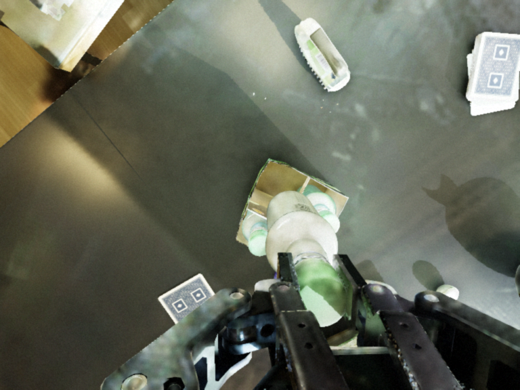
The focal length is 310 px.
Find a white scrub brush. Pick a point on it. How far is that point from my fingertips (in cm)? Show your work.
Where the fingertips would meet: pixel (311, 270), depth ≈ 17.0 cm
White scrub brush: pixel (321, 60), depth ≈ 44.0 cm
Ahead = object depth - fingertip depth = 44.0 - 17.0 = 27.0 cm
Right of the fingertips ≈ 6.0 cm
Down from the fingertips ≈ -23.1 cm
Total distance = √(ahead² + right² + down²) = √(27.0² + 6.0² + (-23.1)²) = 36.0 cm
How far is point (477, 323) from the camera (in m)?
0.103
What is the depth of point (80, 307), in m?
0.541
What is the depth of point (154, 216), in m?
0.511
